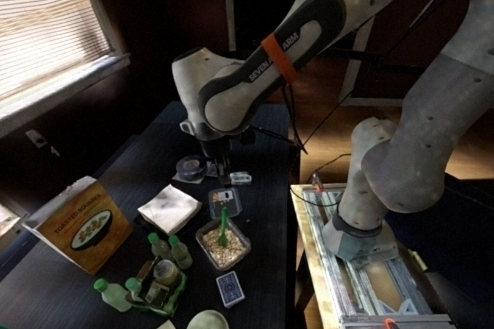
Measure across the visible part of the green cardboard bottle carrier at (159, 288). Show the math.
True size ≈ 15.0 cm
Endpoints: (137, 275), (180, 300)
Apparent size = √((180 - 137)² + (300 - 275)²) = 50 px
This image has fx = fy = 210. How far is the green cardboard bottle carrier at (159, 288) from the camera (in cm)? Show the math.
Distance from the camera = focal length × true size / apparent size = 210 × 15.0 / 50 = 63.0 cm
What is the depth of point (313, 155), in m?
2.339
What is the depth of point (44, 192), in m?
1.315
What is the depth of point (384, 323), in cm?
52.5
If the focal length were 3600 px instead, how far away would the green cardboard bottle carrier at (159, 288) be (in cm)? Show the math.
Distance from the camera = focal length × true size / apparent size = 3600 × 15.0 / 50 = 1080.0 cm
